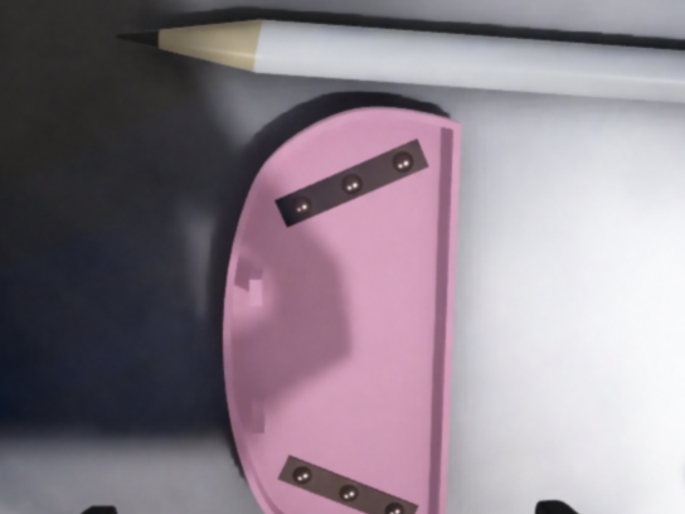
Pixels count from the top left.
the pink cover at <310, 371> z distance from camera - 0.144 m.
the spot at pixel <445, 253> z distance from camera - 0.140 m.
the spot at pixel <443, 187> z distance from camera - 0.137 m.
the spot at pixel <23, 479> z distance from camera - 0.150 m.
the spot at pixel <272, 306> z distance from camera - 0.141 m.
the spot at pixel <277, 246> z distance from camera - 0.138 m.
